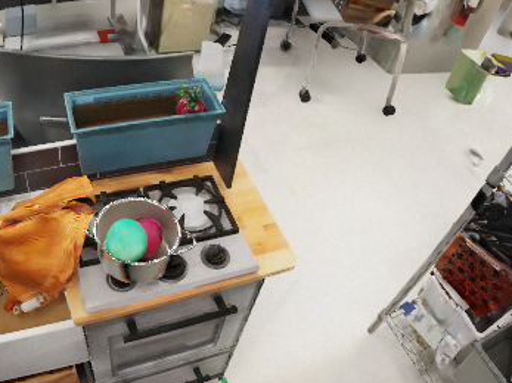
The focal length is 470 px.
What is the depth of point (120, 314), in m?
0.69
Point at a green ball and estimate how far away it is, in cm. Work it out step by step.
Location: (132, 245)
Endpoints: (106, 240), (147, 240)
Apparent span = 147 - 106 = 41 px
Physical span ~ 5.8 cm
Distance from the camera = focal length * physical span / apparent span = 470 * 5.8 / 41 = 66.5 cm
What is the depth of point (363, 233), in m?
1.71
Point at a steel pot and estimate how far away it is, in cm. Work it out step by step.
Location: (127, 211)
Endpoints: (107, 204), (165, 272)
Apparent span = sqrt((165 - 107)**2 + (272 - 204)**2) = 89 px
Physical span ~ 13.5 cm
Distance from the camera = focal length * physical span / apparent span = 470 * 13.5 / 89 = 71.3 cm
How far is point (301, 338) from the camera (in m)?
1.37
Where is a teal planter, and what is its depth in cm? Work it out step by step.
Location: (161, 136)
Endpoints: (141, 84), (154, 163)
Apparent span = sqrt((154 - 141)**2 + (163 - 84)**2) = 80 px
Physical span ~ 14.4 cm
Distance from the camera = focal length * physical span / apparent span = 470 * 14.4 / 80 = 84.6 cm
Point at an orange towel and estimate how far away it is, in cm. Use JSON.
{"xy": [39, 236], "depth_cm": 62.1}
